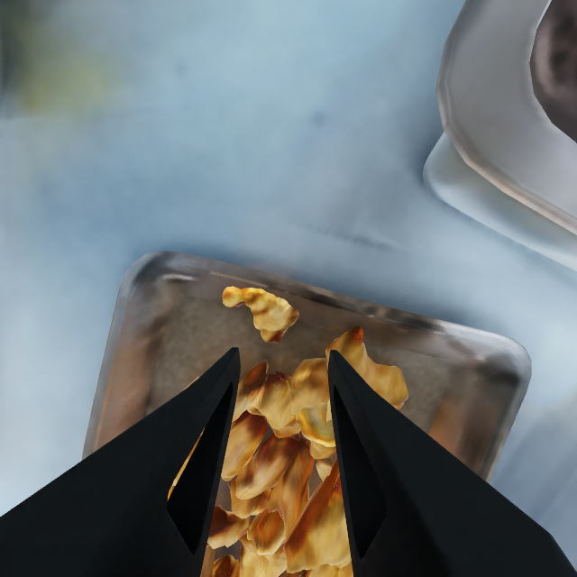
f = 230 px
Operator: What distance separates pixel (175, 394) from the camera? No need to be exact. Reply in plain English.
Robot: Close to 0.16 meters.
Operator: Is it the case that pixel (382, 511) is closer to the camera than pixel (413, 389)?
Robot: yes
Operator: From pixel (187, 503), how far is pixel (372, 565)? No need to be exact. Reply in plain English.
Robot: Roughly 0.06 meters.
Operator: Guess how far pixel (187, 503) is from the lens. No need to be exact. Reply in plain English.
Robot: The depth is 0.07 meters.
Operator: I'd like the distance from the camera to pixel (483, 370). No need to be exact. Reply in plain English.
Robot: Estimated at 0.15 meters.
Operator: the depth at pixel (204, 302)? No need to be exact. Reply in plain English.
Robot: 0.16 meters.
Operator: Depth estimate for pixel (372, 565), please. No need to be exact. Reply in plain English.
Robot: The depth is 0.06 meters.
